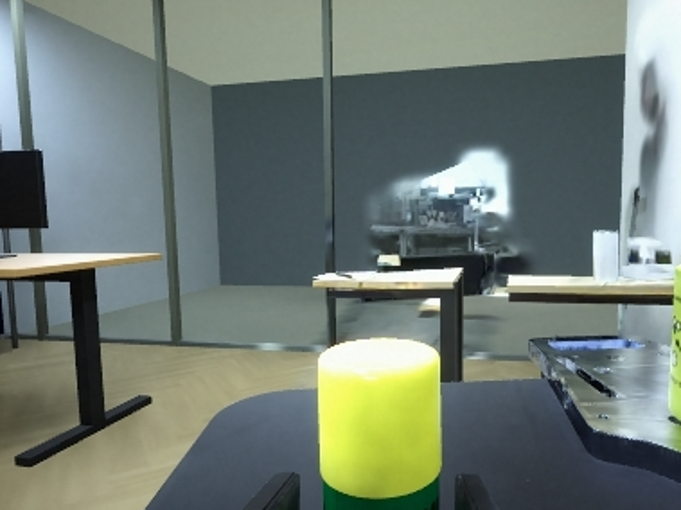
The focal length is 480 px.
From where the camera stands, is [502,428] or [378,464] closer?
[378,464]

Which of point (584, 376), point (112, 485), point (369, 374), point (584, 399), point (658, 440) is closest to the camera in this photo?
point (369, 374)

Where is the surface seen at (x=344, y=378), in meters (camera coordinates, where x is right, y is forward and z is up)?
(0.002, 0.107, -0.028)

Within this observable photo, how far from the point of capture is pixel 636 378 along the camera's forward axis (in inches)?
13.71

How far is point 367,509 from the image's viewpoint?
10.7 cm

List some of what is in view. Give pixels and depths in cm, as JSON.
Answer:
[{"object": "silver metal plate", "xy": [595, 392], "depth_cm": 32.5}]

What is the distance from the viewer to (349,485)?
0.108 meters

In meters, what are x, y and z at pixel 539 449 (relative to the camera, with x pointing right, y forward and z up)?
(0.128, 0.285, -0.124)

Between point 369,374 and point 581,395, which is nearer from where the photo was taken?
point 369,374

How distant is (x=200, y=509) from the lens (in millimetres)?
255

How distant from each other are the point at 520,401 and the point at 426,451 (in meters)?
0.293

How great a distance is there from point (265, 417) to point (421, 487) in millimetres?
277

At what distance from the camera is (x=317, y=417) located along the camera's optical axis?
360mm

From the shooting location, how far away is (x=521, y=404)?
0.356 metres

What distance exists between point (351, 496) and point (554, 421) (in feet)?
0.891

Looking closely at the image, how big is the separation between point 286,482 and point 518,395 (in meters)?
0.300

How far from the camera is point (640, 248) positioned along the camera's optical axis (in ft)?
4.247

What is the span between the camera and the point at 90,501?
162.6 cm
